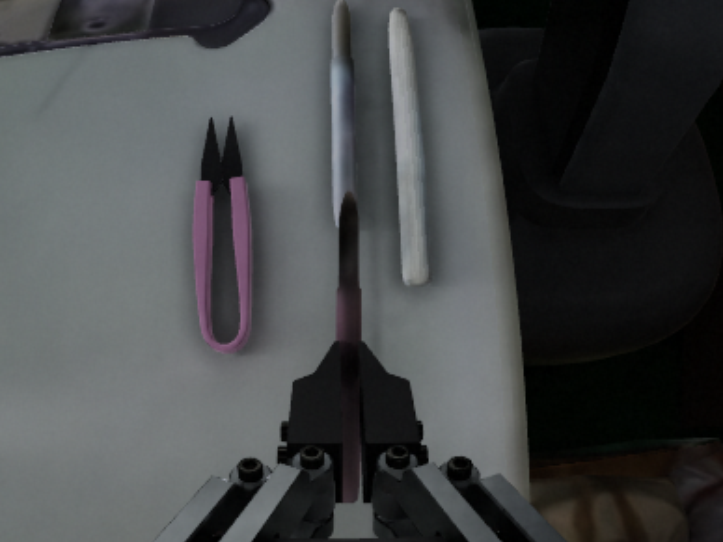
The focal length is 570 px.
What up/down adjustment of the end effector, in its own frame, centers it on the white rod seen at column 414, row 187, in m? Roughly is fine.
The up/down move of the end effector in its own frame that lines it up with the white rod seen at column 414, row 187 is 0.04 m up.

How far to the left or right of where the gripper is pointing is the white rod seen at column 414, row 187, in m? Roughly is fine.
I need to move sideways to line up with the white rod seen at column 414, row 187, and the move is 0.03 m right.

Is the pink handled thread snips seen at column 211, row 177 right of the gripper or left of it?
In the photo, the pink handled thread snips seen at column 211, row 177 is found to the left of the gripper.

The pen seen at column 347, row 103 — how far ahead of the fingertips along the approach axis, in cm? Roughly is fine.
The pen seen at column 347, row 103 lies ahead of the gripper tips, along the gripper axis, by 9 cm.

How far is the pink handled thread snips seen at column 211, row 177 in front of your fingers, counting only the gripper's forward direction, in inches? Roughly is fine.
Looking down the gripper's axis, the fingertips are behind the pink handled thread snips seen at column 211, row 177 by 3 in.

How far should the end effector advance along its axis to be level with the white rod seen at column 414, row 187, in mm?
The forward distance from the fingertips along the tool axis to the white rod seen at column 414, row 187 is 65 mm.

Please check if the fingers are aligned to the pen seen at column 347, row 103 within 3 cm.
no

